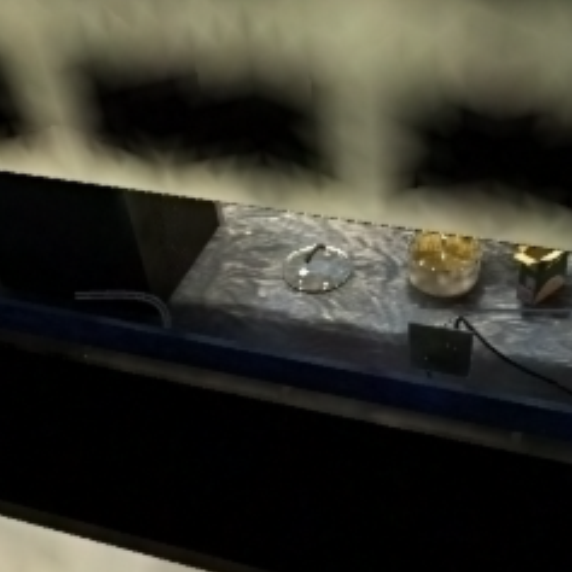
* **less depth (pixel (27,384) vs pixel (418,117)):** pixel (418,117)
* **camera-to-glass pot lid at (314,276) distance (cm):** 192
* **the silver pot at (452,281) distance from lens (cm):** 181
